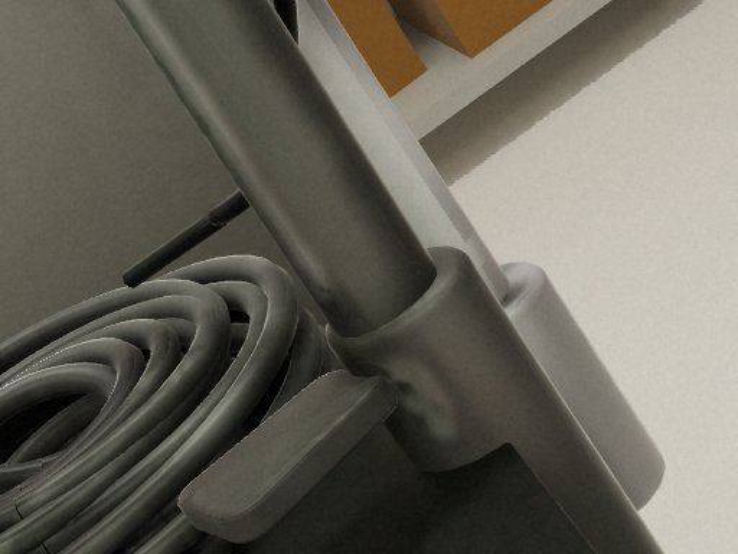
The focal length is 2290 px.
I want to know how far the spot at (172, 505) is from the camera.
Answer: Around 456 mm
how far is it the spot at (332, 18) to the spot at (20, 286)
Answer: Around 274 mm
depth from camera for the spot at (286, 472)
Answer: Around 407 mm
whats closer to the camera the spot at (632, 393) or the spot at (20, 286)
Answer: The spot at (20, 286)
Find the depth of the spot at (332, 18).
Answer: Around 446 mm
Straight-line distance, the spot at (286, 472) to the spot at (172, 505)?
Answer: Around 56 mm
